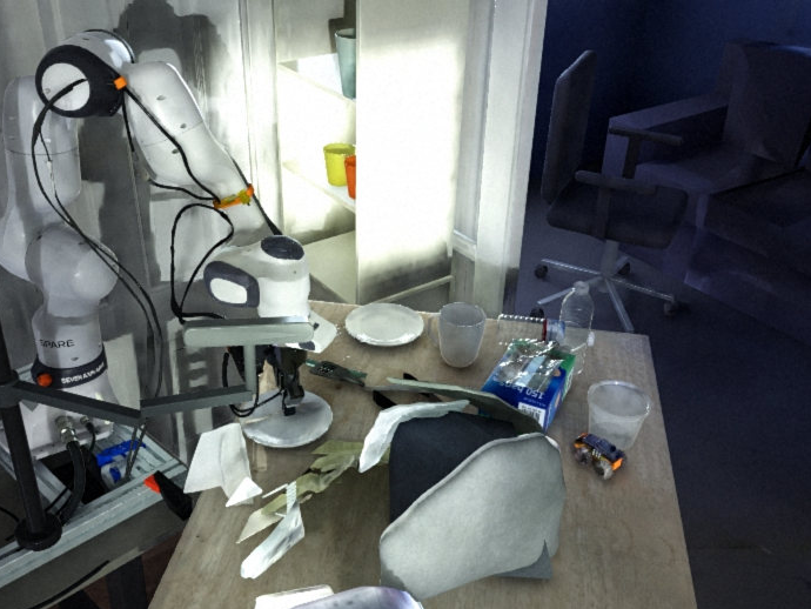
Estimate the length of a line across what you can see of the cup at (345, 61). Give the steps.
Physical size ≈ 13.8 cm
Endpoints: (345, 29), (345, 96)
Size in the image = 96 - 29 = 67 px
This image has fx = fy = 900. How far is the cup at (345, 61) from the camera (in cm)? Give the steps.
Distance from the camera = focal length × physical size / size in the image = 900 × 13.8 / 67 = 185.4 cm
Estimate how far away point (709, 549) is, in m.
2.689
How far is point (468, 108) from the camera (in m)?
2.113
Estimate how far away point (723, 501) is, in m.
2.865
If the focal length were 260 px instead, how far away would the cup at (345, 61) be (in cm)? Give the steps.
Distance from the camera = focal length × physical size / size in the image = 260 × 13.8 / 67 = 53.6 cm
